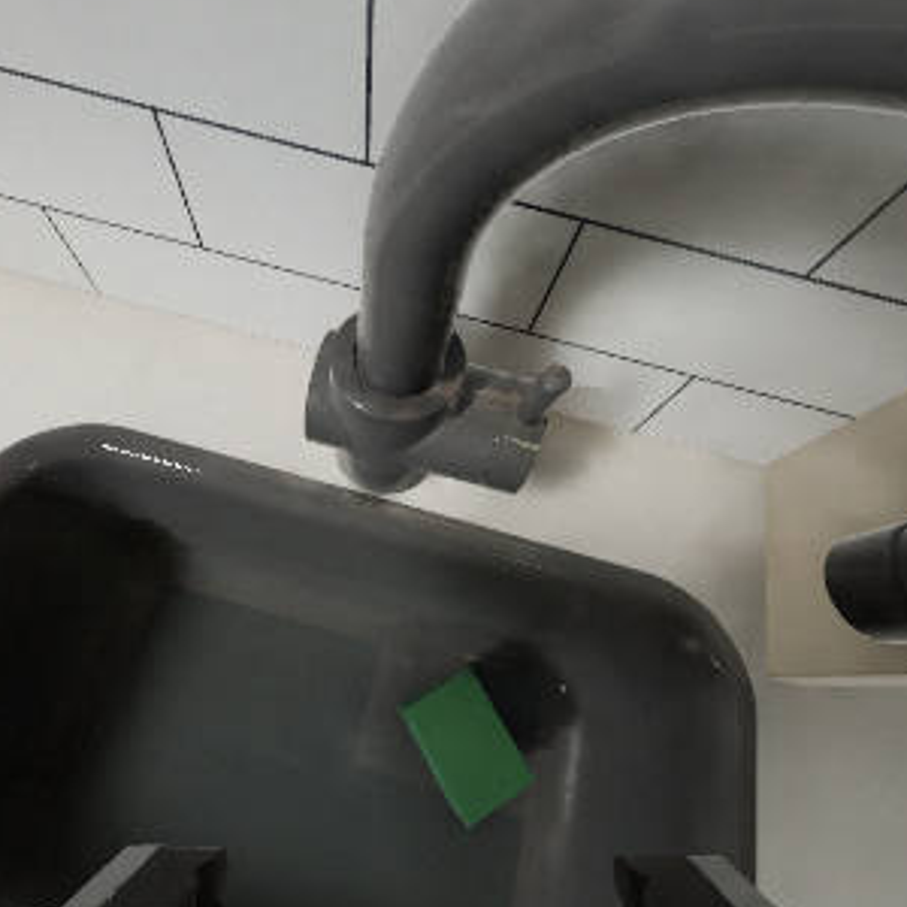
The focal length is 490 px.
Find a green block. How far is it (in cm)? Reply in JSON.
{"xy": [470, 742], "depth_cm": 15.8}
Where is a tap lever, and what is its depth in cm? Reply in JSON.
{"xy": [515, 448], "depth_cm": 12.5}
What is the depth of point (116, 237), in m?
0.148
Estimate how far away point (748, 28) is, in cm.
4.0
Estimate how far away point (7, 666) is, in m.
0.159
